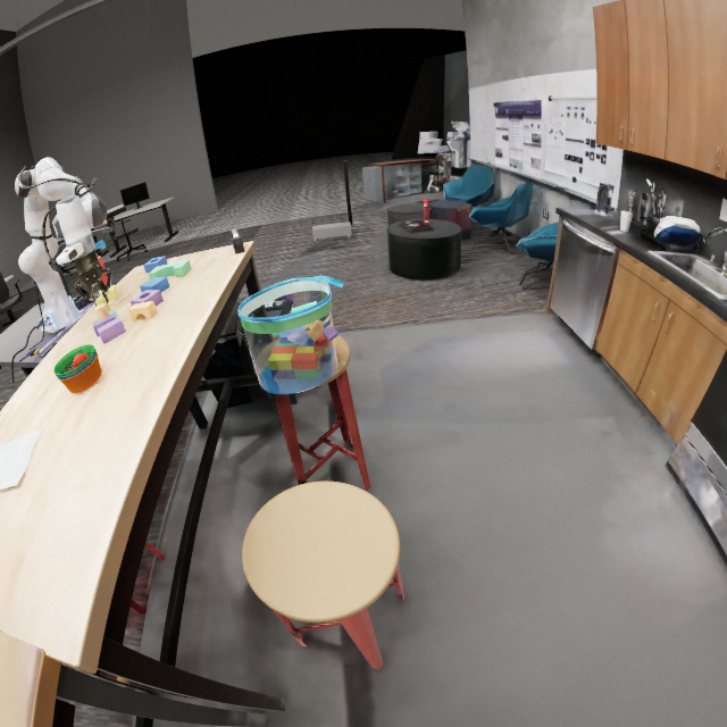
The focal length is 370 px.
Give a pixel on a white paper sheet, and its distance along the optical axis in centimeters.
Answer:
[10, 456], 51.1 centimeters

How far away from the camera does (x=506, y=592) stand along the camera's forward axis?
1.12 m

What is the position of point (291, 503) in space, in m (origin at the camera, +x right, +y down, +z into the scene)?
(-0.164, 0.319, 0.789)

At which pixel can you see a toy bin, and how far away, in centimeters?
[294,309], 118.5 centimeters

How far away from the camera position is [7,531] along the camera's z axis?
1.220 ft

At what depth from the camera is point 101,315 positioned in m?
0.90

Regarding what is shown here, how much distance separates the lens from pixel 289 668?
0.96 metres

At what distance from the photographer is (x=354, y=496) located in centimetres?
79.4

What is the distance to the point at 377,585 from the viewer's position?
2.030ft

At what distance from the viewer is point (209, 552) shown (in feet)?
4.43

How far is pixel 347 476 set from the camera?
1.66m

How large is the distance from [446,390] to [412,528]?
89.9cm

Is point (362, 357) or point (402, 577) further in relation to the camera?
point (362, 357)

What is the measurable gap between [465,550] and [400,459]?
0.55 m

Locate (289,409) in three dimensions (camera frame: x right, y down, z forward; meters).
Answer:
(-0.248, 0.153, 1.211)

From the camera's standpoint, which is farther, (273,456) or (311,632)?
(273,456)

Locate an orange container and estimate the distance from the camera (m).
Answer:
[89, 381], 0.682 m

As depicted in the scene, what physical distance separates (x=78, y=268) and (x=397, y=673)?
1.62 m

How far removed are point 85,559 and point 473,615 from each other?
1232mm

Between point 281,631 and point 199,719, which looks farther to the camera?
point 281,631
